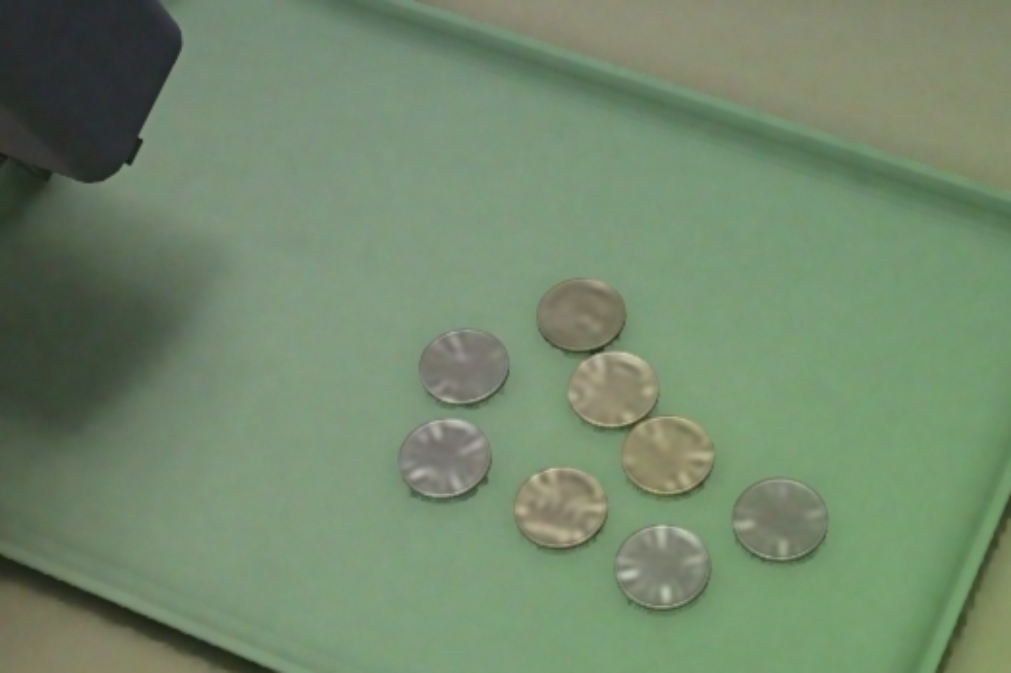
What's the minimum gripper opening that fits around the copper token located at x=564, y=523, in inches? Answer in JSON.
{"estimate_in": 0.9}

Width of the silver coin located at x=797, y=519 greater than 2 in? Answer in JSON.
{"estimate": false}

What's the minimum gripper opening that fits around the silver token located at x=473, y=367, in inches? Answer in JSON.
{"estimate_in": 0.9}

